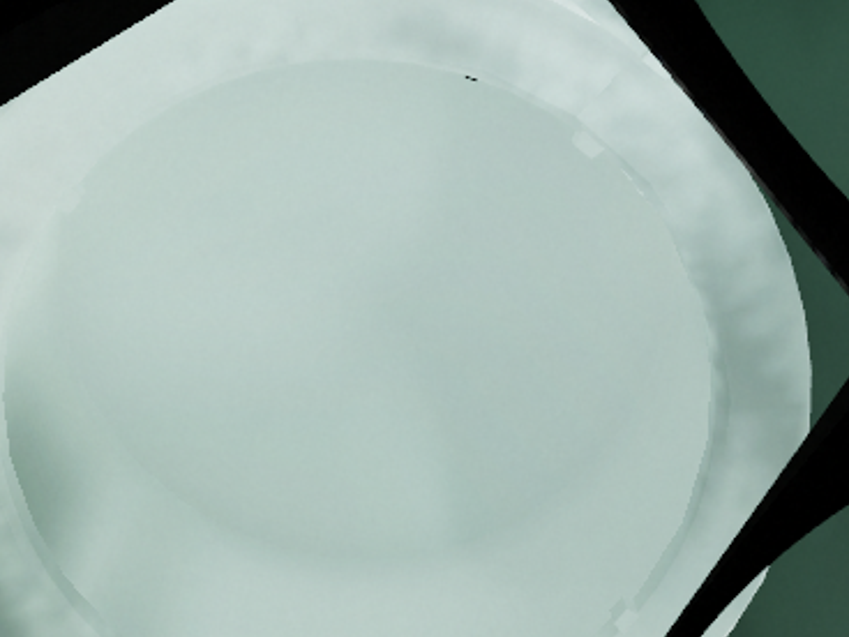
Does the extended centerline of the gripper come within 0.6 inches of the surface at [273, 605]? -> No.
